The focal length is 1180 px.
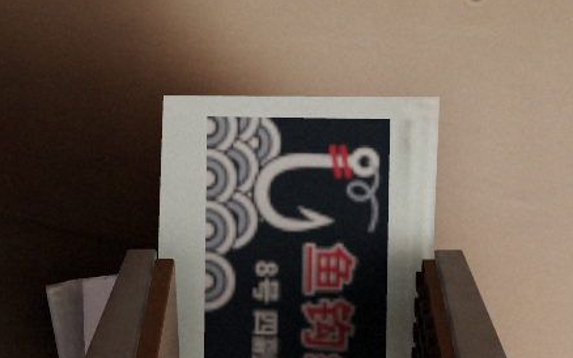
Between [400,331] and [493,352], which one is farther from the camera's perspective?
[400,331]

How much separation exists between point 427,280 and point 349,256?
0.017 metres

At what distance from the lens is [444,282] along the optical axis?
178mm

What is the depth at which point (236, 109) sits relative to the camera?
192 millimetres

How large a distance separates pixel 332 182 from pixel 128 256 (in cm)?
3.5

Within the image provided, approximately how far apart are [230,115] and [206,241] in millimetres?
21

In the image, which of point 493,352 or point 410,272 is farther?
point 410,272

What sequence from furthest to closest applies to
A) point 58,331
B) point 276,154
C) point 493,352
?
point 58,331, point 276,154, point 493,352

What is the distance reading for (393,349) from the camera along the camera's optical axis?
0.194 metres

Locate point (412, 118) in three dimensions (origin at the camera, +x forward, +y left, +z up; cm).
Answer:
(19.1, -2.0, 1.0)

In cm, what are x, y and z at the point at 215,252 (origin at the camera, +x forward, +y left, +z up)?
(19.4, 1.2, -1.2)

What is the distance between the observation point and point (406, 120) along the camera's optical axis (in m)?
0.191

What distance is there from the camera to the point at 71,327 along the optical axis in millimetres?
246

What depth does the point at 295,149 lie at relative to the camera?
19.2cm

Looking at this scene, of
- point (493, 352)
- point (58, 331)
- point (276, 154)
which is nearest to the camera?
point (493, 352)

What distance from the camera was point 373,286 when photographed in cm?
19.3

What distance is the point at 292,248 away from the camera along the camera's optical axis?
193 mm

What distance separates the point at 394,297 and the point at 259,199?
2.7 cm

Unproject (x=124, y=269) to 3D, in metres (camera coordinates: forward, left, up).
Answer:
(0.182, 0.025, -0.014)

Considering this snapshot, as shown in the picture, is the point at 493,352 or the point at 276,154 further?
the point at 276,154

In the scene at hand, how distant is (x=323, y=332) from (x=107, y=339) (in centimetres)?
4.2

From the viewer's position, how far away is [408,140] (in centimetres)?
19.2
